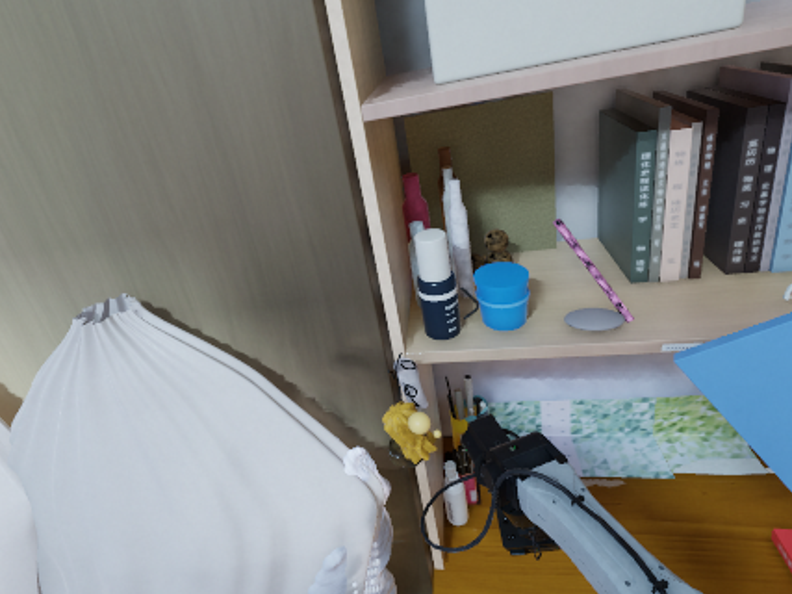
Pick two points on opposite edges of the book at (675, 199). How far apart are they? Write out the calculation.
Actual span ≈ 22.1 cm
Endpoints: (670, 280), (681, 122)
Span in the image = √((681 − 670)² + (280 − 122)²) = 158 px
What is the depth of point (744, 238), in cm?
64.0
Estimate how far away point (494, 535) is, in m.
0.873
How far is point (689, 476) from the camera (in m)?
0.899
